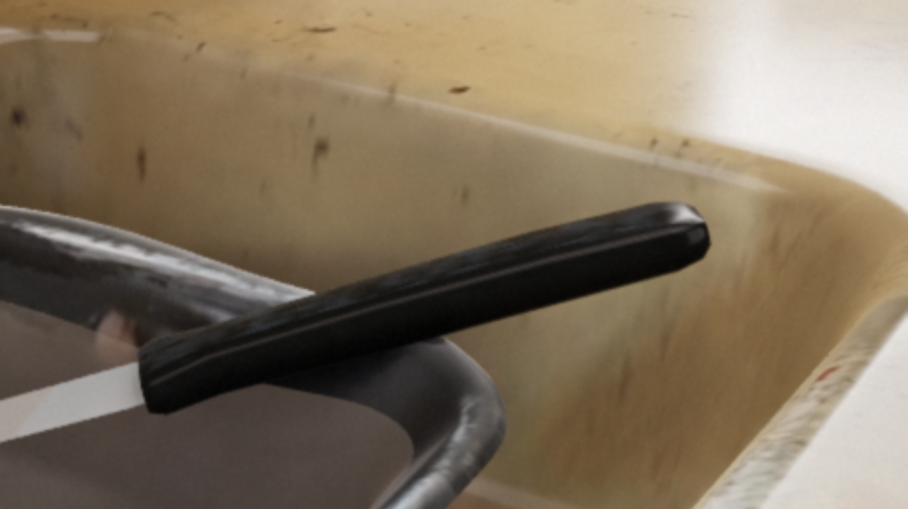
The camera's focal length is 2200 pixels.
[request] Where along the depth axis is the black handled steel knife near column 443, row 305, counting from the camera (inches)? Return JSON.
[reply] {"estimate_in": 21.4}
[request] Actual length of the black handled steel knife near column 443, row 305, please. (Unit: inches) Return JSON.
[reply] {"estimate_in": 6.8}
